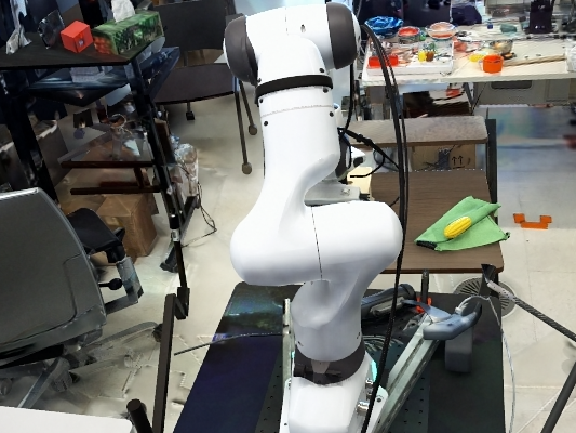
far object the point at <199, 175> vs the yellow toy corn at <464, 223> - the point at <199, 175>
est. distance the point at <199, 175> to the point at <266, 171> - 2.52 metres
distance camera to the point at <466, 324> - 1.19 metres
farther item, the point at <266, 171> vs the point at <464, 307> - the point at <464, 307>
